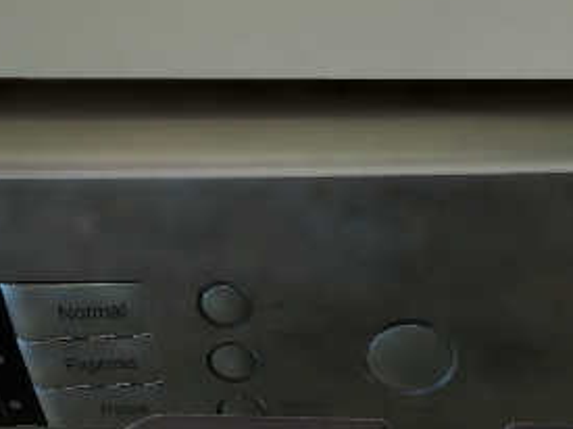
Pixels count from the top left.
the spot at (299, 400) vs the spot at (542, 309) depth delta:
0.025 meters
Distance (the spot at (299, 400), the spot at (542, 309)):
0.064 meters
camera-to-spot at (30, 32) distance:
0.153 meters
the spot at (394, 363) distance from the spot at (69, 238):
0.078 meters
